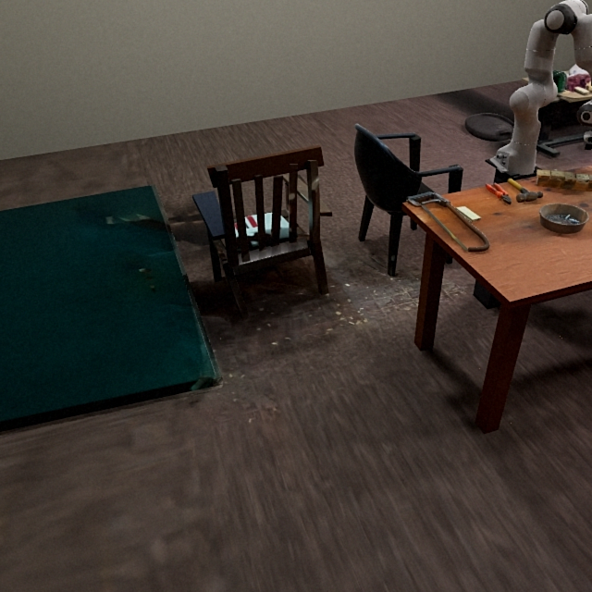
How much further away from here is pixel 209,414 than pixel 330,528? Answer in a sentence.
Seen from the camera, pixel 209,414 lies further off than pixel 330,528 by about 0.46 m.
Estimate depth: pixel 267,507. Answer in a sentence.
Pixel 267,507 appears at a camera distance of 2.06 m.
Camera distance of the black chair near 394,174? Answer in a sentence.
The black chair near 394,174 sits 2.83 m from the camera.
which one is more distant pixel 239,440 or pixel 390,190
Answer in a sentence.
Between pixel 239,440 and pixel 390,190, the object deeper in the scene is pixel 390,190.
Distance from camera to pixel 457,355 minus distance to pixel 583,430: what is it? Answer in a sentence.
How much farther pixel 457,355 is than pixel 583,430 from the camera: 0.40 m.
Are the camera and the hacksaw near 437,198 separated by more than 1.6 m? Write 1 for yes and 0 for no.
1
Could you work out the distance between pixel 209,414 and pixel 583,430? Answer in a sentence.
The straight-line distance between pixel 209,414 and pixel 583,430 is 1.60 m.
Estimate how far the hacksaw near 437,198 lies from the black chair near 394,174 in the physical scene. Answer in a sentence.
The distance from the black chair near 394,174 to the hacksaw near 437,198 is 0.57 m.
